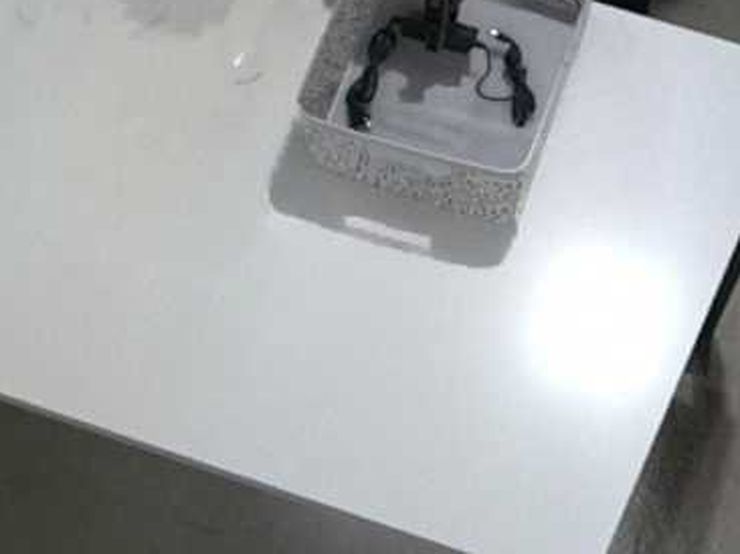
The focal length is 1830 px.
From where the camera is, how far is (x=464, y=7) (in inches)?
93.46

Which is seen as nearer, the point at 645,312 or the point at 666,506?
the point at 645,312

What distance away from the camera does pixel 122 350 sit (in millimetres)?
2166

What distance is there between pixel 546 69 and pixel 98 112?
0.567 metres

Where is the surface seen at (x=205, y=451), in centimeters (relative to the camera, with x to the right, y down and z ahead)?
(-18.9, 20.1, 210.6)

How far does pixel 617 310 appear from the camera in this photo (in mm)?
2178

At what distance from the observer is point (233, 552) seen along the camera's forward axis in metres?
2.840

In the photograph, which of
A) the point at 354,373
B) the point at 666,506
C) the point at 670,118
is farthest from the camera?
the point at 666,506

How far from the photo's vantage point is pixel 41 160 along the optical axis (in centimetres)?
228.5

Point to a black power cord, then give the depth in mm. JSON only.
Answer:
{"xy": [461, 39], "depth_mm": 2272}

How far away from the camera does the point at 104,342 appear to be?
7.122 feet

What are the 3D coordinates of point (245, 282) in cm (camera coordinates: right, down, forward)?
(-14.9, 0.6, 220.4)

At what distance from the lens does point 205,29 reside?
2.370 meters

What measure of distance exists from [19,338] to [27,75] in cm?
36.8

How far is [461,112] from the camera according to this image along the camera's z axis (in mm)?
2302

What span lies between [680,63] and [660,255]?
279 mm

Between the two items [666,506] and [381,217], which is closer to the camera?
[381,217]

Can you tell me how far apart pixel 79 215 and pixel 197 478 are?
762 mm
